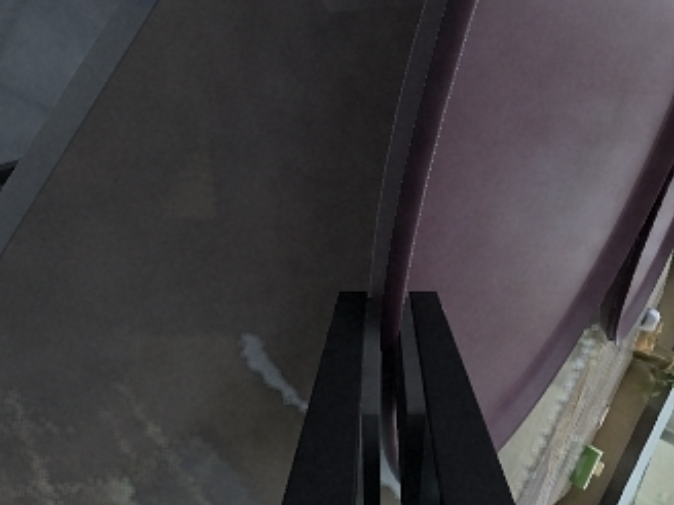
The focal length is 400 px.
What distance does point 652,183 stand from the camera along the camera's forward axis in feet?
0.980

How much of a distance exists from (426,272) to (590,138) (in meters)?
0.123

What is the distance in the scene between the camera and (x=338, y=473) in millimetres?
48

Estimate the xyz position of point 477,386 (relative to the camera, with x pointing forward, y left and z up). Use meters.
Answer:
(0.197, -0.077, -0.073)

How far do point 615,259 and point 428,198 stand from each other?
304 millimetres

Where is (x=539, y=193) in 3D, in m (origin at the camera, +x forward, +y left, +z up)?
(0.152, -0.084, 0.022)

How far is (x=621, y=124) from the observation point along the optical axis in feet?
0.655

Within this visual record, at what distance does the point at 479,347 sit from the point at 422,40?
0.469ft

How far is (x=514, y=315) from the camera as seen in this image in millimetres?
195

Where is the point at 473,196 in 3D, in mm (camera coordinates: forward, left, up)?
(114, -42, 16)

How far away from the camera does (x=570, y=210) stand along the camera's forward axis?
193 millimetres

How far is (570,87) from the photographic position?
0.438 feet

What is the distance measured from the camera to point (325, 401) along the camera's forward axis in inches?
2.35

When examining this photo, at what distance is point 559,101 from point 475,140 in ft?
0.178

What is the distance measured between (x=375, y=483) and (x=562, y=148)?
145 mm

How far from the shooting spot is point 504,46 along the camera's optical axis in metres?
0.096

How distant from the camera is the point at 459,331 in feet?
0.484
